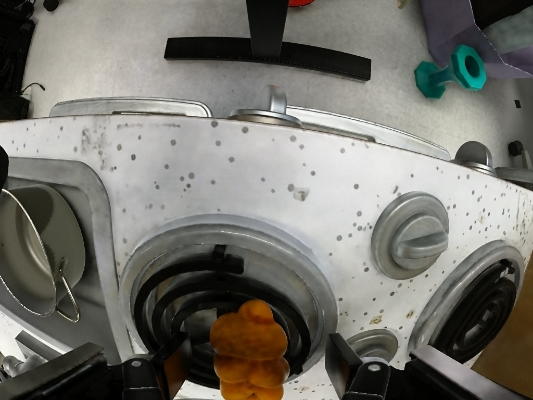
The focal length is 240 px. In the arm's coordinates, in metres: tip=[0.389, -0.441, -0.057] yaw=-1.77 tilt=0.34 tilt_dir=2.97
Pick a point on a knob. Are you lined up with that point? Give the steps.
Knob: pixel (471, 153)
Spot straight below the gripper: (259, 332)
Offset right in the picture: about 0.189 m
Offset up in the picture: about 0.108 m
Picture right, in the arm's axes = (cos(yaw), sin(yaw)) = (cos(-1.77), sin(-1.77)) = (-0.198, -0.980)
Picture up, in the arm's axes = (-sin(yaw), cos(yaw)) = (0.980, -0.198)
Move = offset right * picture right + offset up * picture up = 0.189 * (-0.198, -0.980) + 0.108 * (0.980, -0.198) = (0.068, -0.207) m
Target = tip + move = (0.389, -0.441) + (0.068, -0.207) = (0.457, -0.648) m
Distance to move = sqrt(0.068^2 + (-0.207)^2) = 0.218 m
Lined up (within 0.02 m)? 0.218 >= 0.02, so no
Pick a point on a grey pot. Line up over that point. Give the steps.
Grey pot: pixel (50, 252)
Spot straight below the gripper: (259, 332)
Offset right in the picture: about -0.168 m
Offset up in the picture: about 0.029 m
Picture right, in the arm's axes = (cos(yaw), sin(yaw)) = (cos(-1.77), sin(-1.77)) = (-0.198, -0.980)
Picture up, in the arm's axes = (-sin(yaw), cos(yaw)) = (0.980, -0.198)
Move = offset right * picture right + offset up * picture up = -0.168 * (-0.198, -0.980) + 0.029 * (0.980, -0.198) = (0.062, 0.159) m
Target = tip + move = (0.389, -0.441) + (0.062, 0.159) = (0.451, -0.282) m
Distance to move = sqrt(0.062^2 + 0.159^2) = 0.171 m
Already lined up (within 0.02 m)? 0.171 >= 0.02, so no
